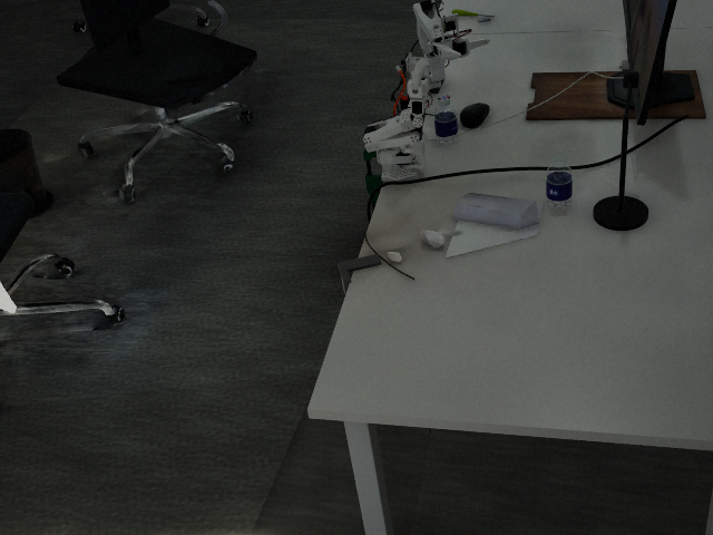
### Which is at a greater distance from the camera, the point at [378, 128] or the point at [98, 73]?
the point at [98, 73]

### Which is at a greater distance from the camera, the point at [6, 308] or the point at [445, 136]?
the point at [6, 308]

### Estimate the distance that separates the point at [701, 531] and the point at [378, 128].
126 centimeters

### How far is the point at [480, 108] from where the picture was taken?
257 centimeters

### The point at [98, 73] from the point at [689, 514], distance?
271 centimeters

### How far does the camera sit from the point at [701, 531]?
234 centimeters

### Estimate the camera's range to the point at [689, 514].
238 centimeters

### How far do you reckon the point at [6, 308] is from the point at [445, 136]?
157 centimeters

